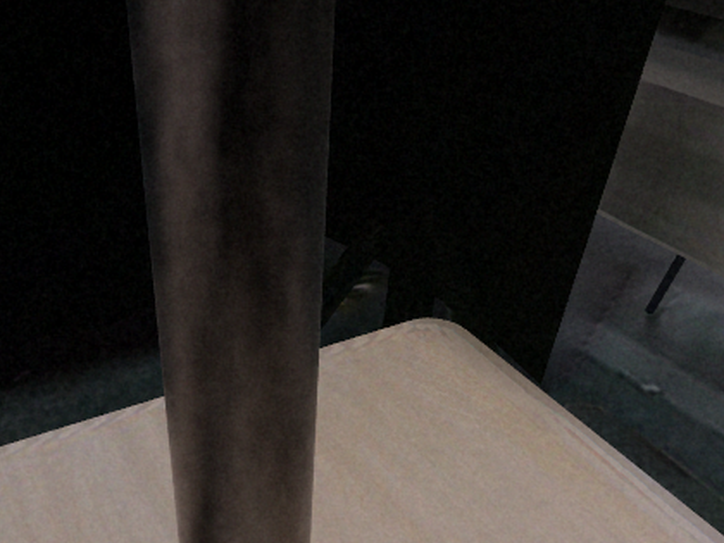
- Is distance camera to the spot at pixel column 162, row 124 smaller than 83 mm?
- Yes.
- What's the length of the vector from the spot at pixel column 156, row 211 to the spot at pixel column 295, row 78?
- 18 mm.
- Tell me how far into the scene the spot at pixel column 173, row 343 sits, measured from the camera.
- 76 mm.
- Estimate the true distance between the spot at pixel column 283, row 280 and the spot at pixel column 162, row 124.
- 18 mm.
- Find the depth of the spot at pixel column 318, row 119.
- 67 mm.
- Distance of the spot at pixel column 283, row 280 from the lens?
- 72 mm.
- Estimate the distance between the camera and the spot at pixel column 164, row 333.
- 77 mm.
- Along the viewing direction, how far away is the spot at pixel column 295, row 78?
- 63 mm.
